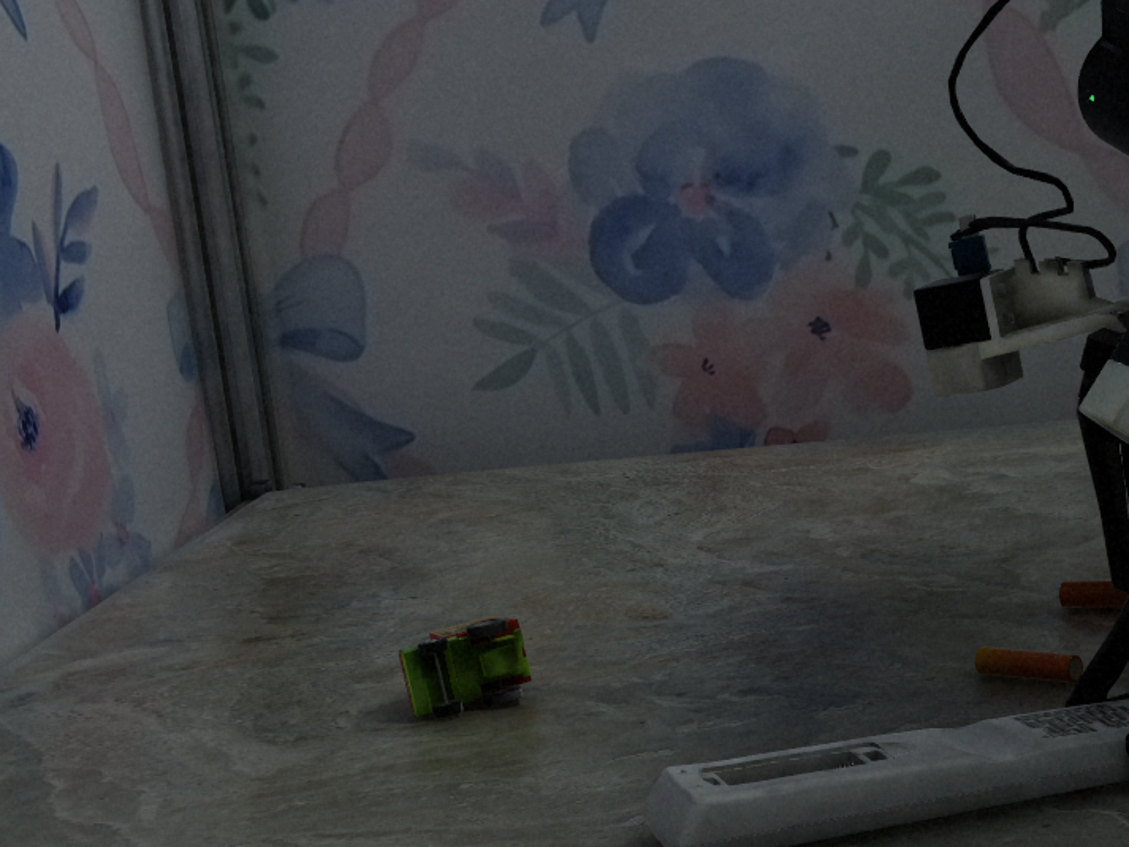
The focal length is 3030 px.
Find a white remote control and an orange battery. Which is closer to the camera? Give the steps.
White remote control: pixel (778, 790), depth ≈ 94.9 cm
Orange battery: pixel (1022, 665), depth ≈ 112.5 cm
Depths: 94.9 < 112.5
Answer: white remote control
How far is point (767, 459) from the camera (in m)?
1.621
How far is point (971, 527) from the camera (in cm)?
140.0
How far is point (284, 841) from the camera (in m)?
1.029
